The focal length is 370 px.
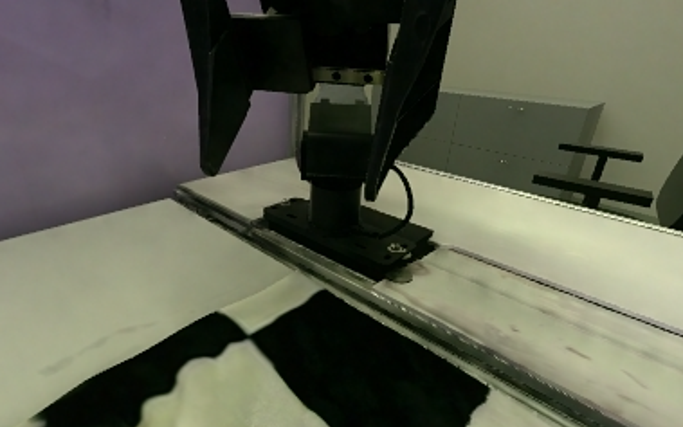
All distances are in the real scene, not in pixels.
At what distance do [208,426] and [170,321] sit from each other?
131 mm

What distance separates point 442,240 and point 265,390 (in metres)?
0.309

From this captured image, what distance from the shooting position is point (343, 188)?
42.5 cm

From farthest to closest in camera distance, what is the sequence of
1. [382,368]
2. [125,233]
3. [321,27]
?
[125,233]
[382,368]
[321,27]

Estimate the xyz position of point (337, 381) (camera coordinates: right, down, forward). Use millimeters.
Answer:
(-5, 120, 268)

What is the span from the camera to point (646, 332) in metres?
0.373

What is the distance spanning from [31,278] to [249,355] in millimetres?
270

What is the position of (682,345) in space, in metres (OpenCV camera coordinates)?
(0.297, 0.117, 0.361)

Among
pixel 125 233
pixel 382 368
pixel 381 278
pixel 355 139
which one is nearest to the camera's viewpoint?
pixel 382 368

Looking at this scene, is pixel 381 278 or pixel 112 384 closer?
pixel 112 384

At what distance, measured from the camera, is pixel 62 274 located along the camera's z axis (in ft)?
1.209

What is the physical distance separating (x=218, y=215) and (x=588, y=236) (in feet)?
1.702

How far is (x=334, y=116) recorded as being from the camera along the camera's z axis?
0.391 m

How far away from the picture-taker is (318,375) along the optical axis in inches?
10.63

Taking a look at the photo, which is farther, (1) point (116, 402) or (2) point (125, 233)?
(2) point (125, 233)

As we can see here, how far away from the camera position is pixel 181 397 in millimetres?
233

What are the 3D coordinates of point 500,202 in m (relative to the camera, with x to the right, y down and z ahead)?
(0.254, -0.018, 0.640)

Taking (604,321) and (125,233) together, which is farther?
(125,233)

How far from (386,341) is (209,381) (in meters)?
0.140

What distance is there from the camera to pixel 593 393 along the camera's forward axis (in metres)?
0.296

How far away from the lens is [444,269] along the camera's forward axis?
1.478ft

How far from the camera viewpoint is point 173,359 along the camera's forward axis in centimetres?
26.0

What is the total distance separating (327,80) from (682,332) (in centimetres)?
39.0
